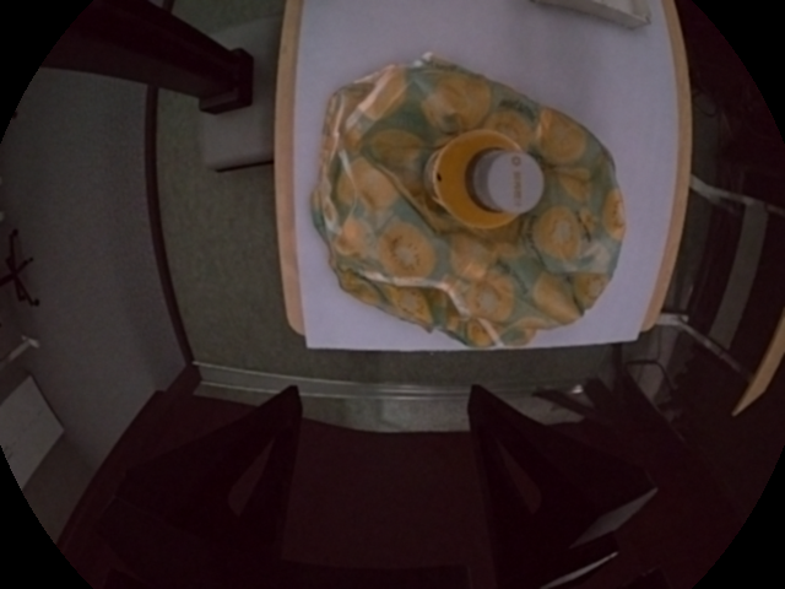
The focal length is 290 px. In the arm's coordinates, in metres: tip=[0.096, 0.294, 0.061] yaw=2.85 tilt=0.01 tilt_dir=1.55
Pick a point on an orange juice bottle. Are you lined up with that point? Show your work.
Orange juice bottle: pixel (443, 169)
Going straight down, the gripper lands at: (384, 278)
Error right in the image ≈ 0.031 m
Error up in the image ≈ 0.087 m
Image right, in the arm's axes = (cos(yaw), sin(yaw)) = (cos(2.85), sin(2.85)) = (-0.958, 0.287)
Image up, in the arm's axes = (-sin(yaw), cos(yaw)) = (-0.287, -0.958)
Move = error right × image right + error up × image up = 0.031 × (-0.958, 0.287) + 0.087 × (-0.287, -0.958) = (-0.055, -0.074) m
Target = tip + move = (0.096, 0.294) + (-0.055, -0.074) = (0.041, 0.220) m
Distance to move = √((-0.055)² + (-0.074)²) = 0.092 m
Lined up (within 0.02 m)? 0.092 ≥ 0.02, so no
